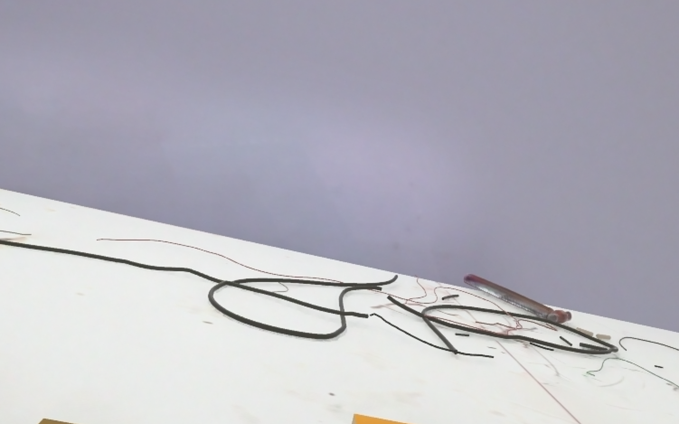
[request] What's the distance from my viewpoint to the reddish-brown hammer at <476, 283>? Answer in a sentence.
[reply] The camera is separated from the reddish-brown hammer at <476, 283> by 56.8 in.
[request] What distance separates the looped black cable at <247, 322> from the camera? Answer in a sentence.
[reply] The photo places the looped black cable at <247, 322> at a depth of 31.2 in.
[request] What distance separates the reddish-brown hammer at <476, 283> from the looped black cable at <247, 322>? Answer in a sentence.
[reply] The straight-line distance between the reddish-brown hammer at <476, 283> and the looped black cable at <247, 322> is 31.7 in.
